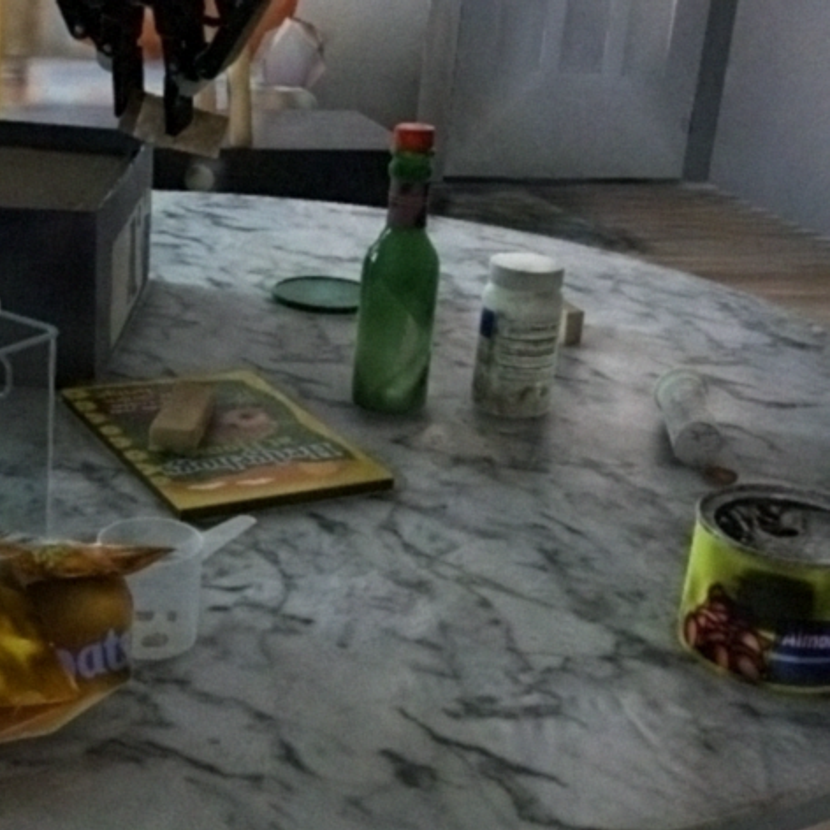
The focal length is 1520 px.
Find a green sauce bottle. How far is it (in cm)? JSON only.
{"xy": [407, 271], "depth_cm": 91.3}
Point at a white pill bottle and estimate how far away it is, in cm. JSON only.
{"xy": [526, 389], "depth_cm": 95.1}
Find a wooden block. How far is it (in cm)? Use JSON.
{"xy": [180, 433], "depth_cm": 84.4}
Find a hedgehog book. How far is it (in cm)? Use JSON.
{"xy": [222, 477], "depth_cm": 82.4}
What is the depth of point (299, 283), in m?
1.199
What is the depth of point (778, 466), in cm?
91.2
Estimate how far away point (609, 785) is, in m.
0.590
